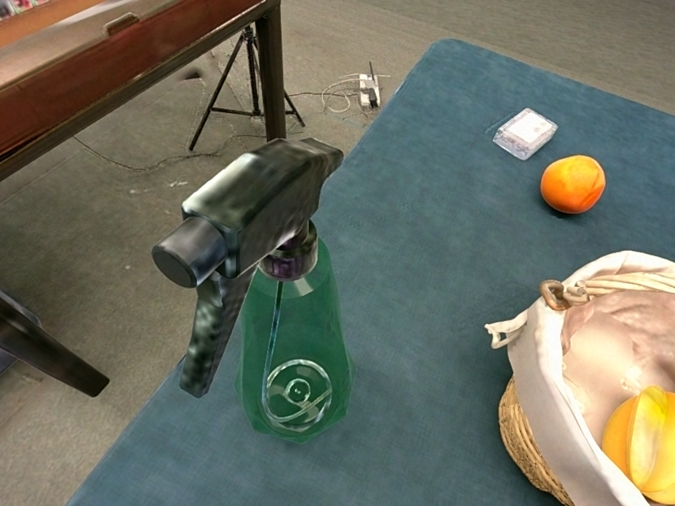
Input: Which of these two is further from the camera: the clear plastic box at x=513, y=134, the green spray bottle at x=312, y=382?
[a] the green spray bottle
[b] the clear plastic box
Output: b
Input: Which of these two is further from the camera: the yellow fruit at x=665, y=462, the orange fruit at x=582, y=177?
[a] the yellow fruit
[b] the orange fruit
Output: b
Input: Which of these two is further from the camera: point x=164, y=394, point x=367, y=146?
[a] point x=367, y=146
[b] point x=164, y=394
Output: a
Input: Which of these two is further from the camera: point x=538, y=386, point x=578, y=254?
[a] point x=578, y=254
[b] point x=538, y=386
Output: a
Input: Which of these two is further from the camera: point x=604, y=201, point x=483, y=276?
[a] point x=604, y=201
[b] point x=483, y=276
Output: a
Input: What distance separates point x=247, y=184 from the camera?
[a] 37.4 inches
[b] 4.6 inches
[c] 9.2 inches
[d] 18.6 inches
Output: b
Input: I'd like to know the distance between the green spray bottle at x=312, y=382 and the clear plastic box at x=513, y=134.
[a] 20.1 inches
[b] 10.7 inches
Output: a
